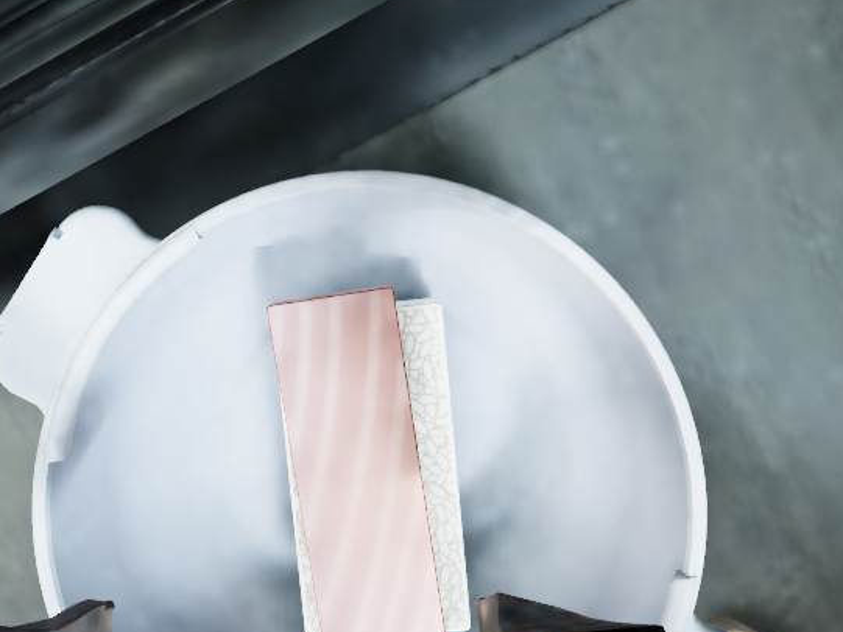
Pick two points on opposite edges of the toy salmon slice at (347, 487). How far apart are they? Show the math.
Real size ≈ 2.5 cm
Edges: (297, 495), (422, 476)
Apparent size = √((422 − 297)² + (495 − 476)²) = 126 px
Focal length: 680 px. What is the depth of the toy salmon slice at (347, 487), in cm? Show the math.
Distance from the camera = focal length × real size ÷ apparent size = 680 × 2.5 ÷ 126 = 13.5 cm
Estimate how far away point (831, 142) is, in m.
0.167
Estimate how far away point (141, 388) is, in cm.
15.1
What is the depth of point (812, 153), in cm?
16.7
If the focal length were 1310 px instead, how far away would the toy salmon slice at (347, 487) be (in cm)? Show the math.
Distance from the camera = focal length × real size ÷ apparent size = 1310 × 2.5 ÷ 126 = 26.0 cm
